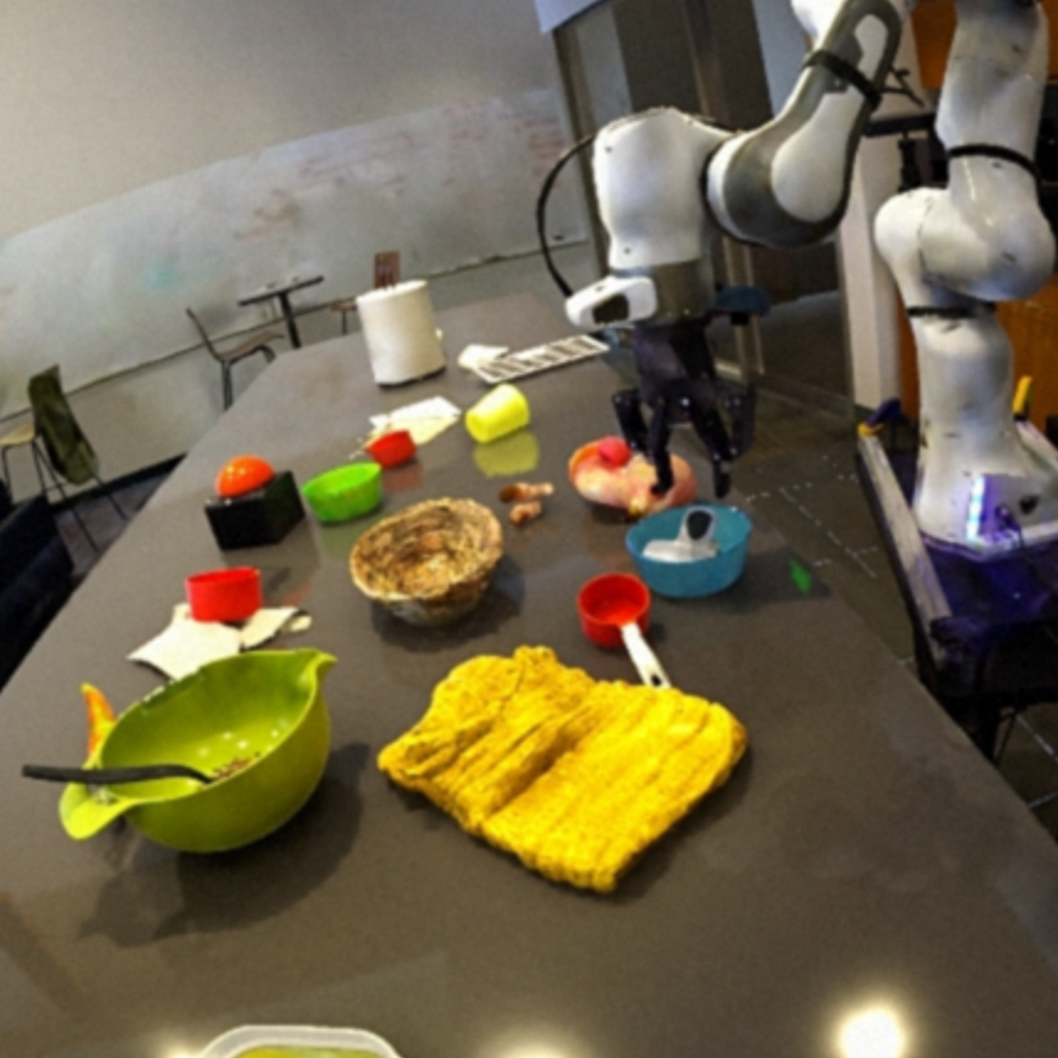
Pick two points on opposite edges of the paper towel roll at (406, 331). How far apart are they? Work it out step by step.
True span: about 16.5 cm
Edge pixels: (367, 341), (436, 324)
Span in pixels = sqrt((436 - 367)^2 + (341 - 324)^2) = 71 px
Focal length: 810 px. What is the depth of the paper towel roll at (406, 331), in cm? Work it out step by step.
Distance from the camera = focal length * true span / span in pixels = 810 * 16.5 / 71 = 188.2 cm
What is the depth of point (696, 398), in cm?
69.9
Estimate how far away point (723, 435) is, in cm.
71.9
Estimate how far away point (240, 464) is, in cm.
106.5
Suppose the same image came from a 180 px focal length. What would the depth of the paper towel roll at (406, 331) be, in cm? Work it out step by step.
Distance from the camera = focal length * true span / span in pixels = 180 * 16.5 / 71 = 41.8 cm
